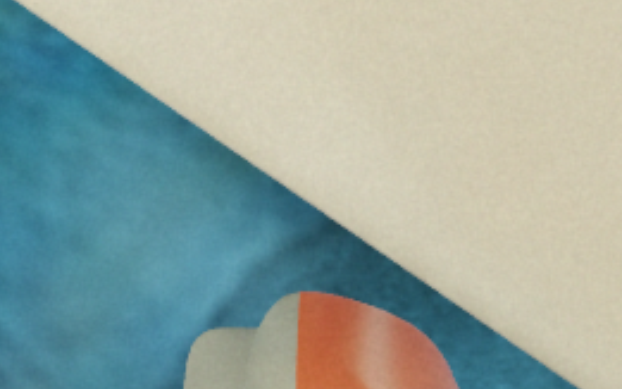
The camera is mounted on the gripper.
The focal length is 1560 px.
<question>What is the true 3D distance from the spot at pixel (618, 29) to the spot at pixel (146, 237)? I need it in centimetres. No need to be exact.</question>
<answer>9 cm</answer>
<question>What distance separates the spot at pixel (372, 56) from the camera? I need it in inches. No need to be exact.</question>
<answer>4 in</answer>
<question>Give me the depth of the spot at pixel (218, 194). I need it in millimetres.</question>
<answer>168 mm</answer>
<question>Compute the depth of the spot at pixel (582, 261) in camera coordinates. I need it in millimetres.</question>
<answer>102 mm</answer>
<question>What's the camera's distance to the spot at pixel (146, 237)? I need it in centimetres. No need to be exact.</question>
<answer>17 cm</answer>
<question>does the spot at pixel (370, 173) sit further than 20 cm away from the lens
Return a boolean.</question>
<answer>false</answer>
